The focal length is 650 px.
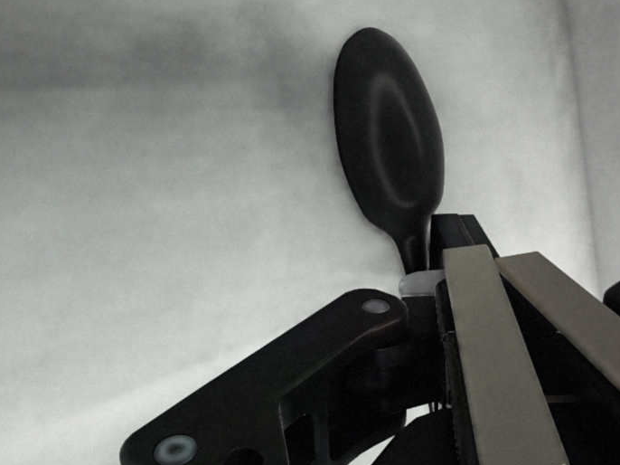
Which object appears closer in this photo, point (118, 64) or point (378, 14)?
point (118, 64)

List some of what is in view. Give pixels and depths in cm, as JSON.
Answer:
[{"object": "black plastic spoon", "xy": [388, 136], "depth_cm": 15.8}]

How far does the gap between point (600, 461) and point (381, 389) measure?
45 mm

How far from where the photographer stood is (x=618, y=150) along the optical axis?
210 millimetres

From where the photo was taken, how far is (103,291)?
0.409 feet

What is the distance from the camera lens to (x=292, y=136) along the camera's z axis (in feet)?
0.500

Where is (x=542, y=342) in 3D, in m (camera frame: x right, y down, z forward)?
(0.039, 0.018, 0.107)

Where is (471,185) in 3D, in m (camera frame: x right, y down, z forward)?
(0.048, -0.014, 0.190)

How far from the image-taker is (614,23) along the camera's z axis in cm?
20.5

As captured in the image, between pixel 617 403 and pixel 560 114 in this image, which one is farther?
pixel 560 114

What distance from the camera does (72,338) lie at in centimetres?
12.1

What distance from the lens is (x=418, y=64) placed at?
17.9 cm

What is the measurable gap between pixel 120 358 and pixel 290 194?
53mm

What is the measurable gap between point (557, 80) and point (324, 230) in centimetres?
11.3

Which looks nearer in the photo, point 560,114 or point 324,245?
point 324,245

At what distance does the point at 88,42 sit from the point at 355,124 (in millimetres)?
64

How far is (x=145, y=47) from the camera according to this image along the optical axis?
0.131m

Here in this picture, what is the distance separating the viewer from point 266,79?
0.487 ft
